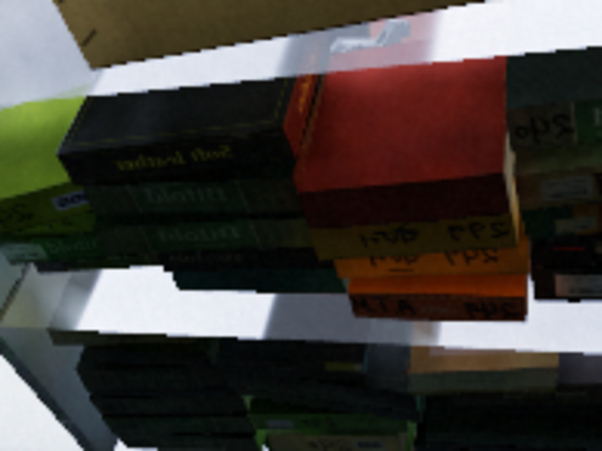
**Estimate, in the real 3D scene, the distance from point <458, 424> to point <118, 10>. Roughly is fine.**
37 cm

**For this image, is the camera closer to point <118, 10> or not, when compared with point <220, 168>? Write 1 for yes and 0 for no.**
1

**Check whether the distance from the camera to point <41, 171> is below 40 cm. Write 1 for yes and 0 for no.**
0

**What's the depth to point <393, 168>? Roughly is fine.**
45 cm

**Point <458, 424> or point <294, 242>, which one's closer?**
point <294, 242>

